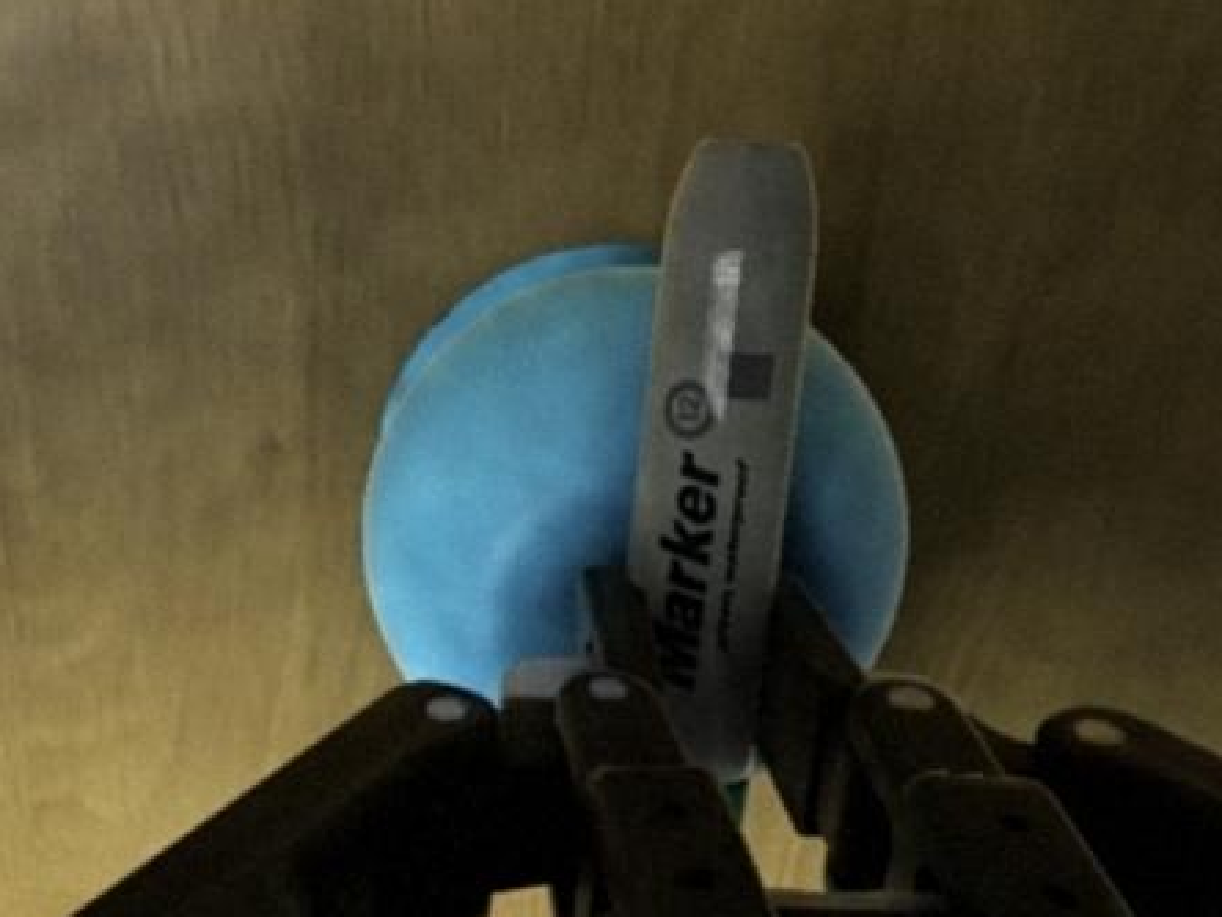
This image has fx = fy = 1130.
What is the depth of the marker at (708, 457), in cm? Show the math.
Real size ≈ 2.0 cm
Opposite edges: (638, 449), (789, 467)
Size in pixels = √((789 − 638)² + (467 − 449)²) = 152 px
Distance = focal length × real size ÷ size in pixels = 1130 × 2.0 ÷ 152 = 14.9 cm
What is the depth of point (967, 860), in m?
0.093
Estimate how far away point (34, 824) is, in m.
0.278
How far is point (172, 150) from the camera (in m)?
0.224
